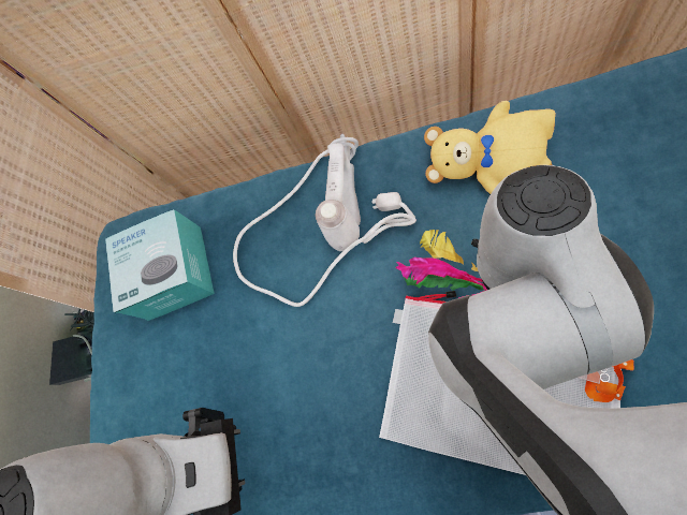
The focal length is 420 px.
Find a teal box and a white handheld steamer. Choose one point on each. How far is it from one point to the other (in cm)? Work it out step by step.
Teal box: at (157, 259), depth ≈ 81.6 cm
White handheld steamer: at (344, 220), depth ≈ 74.7 cm
Offset across the image ≈ 37.1 cm
Depth offset = 81.6 − 74.7 = 6.9 cm
Distance = √(offset across the image² + depth offset²) = √(37.1² + 6.9²) = 37.7 cm
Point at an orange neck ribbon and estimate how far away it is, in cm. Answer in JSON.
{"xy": [612, 392], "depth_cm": 63.2}
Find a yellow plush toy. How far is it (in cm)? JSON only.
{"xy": [500, 140], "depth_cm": 71.5}
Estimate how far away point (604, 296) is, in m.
0.32
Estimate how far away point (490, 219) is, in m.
0.36
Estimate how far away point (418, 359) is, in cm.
72.4
